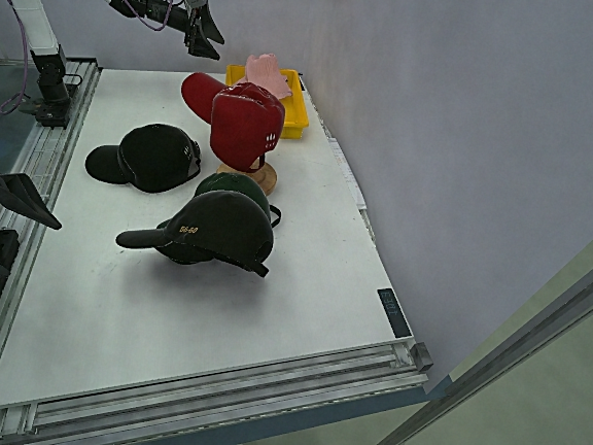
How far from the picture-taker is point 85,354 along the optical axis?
595mm

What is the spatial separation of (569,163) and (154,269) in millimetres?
688

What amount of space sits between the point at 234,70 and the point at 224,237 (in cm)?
91.4

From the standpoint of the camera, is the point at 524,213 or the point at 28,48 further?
the point at 28,48

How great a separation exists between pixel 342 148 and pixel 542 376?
1301 millimetres

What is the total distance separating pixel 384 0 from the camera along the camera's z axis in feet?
2.489

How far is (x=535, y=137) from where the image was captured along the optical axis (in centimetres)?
41.3

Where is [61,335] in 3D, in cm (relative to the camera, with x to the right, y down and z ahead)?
(-39.5, 18.9, 61.2)

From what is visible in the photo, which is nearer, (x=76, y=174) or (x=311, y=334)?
(x=311, y=334)

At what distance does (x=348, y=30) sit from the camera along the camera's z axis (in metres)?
0.963

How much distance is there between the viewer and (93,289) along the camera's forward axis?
67.6 centimetres

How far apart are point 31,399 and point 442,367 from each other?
656 millimetres

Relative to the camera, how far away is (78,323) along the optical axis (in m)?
0.629

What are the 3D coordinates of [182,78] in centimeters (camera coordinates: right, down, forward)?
(-40.2, -50.8, 128.0)

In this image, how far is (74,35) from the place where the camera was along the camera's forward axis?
1229 millimetres

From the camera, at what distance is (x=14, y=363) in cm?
57.4

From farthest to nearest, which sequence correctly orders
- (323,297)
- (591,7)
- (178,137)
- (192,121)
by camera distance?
(192,121)
(178,137)
(323,297)
(591,7)
